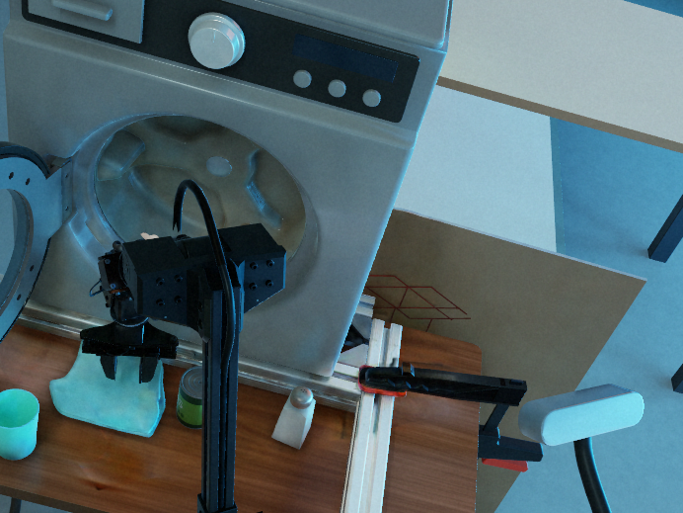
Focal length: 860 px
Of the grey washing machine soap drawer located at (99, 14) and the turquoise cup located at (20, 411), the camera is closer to the grey washing machine soap drawer.
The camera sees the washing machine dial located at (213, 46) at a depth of 0.739 m.
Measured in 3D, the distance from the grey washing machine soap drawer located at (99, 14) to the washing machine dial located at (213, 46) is 0.101 m.
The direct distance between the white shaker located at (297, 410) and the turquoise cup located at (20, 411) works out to 0.292 m.
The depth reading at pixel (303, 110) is 0.782 m.
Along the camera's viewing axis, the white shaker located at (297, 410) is 0.948 m out.
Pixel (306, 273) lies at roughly 0.916 m from the camera.
